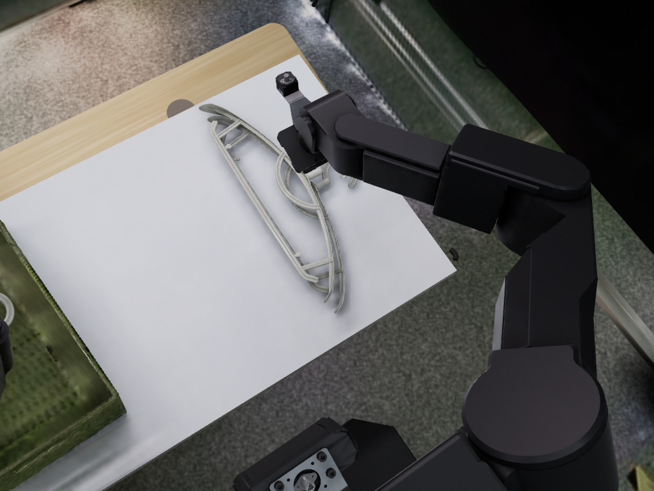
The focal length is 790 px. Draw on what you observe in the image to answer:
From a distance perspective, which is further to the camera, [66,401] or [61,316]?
[66,401]

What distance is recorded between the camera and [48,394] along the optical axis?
1224 mm

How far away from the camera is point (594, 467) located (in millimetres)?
645

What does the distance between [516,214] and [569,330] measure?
0.227 m

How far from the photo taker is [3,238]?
1313 mm

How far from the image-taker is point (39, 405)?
1.216m

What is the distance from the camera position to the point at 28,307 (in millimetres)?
1272

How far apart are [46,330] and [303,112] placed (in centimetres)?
55.6

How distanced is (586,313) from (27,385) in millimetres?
856

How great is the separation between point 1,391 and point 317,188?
61.6 centimetres

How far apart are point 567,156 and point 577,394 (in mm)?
388

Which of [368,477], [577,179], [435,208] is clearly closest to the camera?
[577,179]

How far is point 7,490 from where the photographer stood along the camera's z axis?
1.148 m

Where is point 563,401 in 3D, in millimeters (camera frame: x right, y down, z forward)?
(197, 130, 661)

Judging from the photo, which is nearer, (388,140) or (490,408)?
(490,408)

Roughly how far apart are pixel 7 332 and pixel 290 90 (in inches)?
19.90

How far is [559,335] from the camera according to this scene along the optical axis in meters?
0.752

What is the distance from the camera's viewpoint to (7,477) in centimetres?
109.2

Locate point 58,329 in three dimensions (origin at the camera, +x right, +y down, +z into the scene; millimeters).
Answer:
(-428, 134, 1262)

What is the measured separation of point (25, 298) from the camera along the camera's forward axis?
1277mm

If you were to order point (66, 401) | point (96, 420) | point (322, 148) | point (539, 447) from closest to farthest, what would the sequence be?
1. point (539, 447)
2. point (322, 148)
3. point (96, 420)
4. point (66, 401)

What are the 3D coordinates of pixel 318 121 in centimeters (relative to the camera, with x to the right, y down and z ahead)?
(-1.1, -16.1, 102.9)

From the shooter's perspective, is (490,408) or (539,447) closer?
(539,447)
